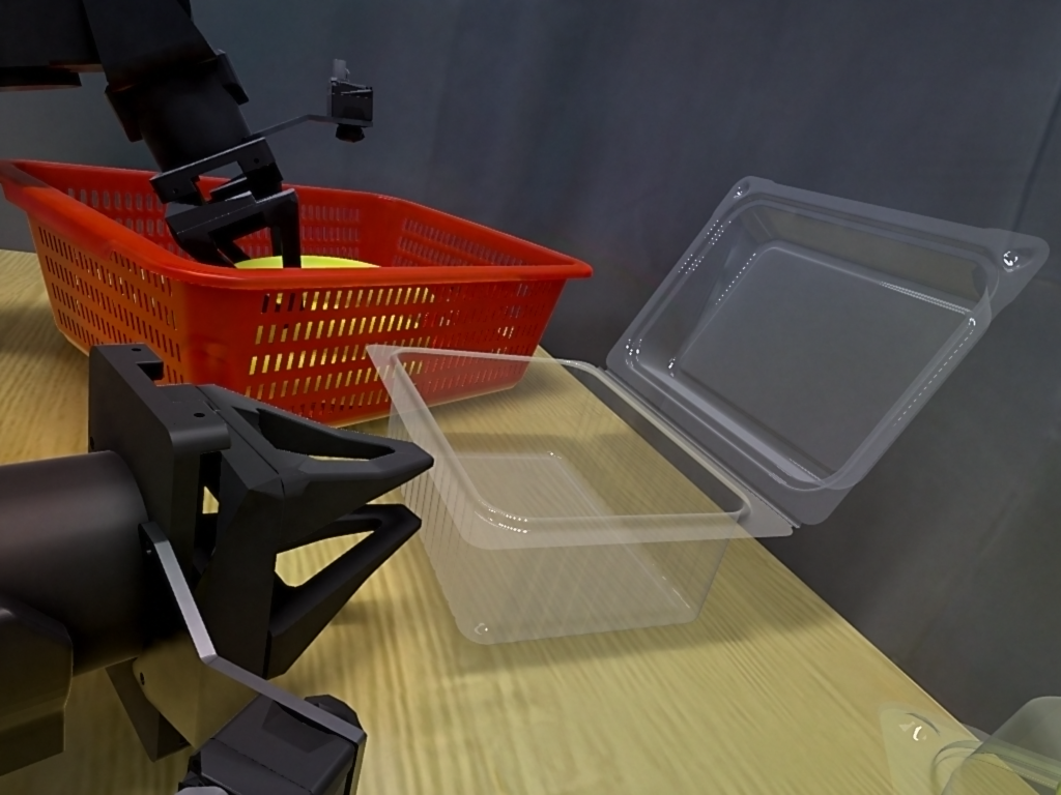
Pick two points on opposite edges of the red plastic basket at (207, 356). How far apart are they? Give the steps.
Physical span: about 34.8 cm
Edges: (43, 279), (544, 329)
Span in the image = sqrt((544 - 43)^2 + (329 - 279)^2) = 503 px
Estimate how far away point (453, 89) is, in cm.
70.5
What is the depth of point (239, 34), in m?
0.633
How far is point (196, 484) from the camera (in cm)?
16.5
